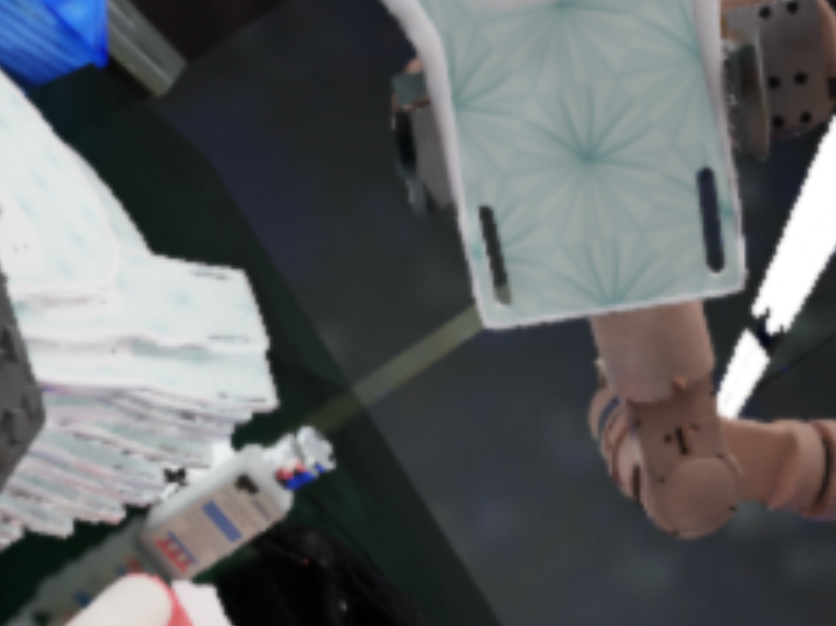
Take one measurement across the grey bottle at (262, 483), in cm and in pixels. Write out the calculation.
True span ≈ 15.9 cm
Edges: (153, 555), (326, 441)
Span in the image = sqrt((326 - 153)^2 + (555 - 441)^2) = 207 px
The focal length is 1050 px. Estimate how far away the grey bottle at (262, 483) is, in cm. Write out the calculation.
Depth = focal length * true span / span in the image = 1050 * 15.9 / 207 = 80.7 cm
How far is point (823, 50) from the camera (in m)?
0.327
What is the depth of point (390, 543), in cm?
154.8
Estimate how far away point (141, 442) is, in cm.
57.0
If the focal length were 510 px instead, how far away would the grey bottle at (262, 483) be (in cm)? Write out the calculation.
Depth = focal length * true span / span in the image = 510 * 15.9 / 207 = 39.2 cm
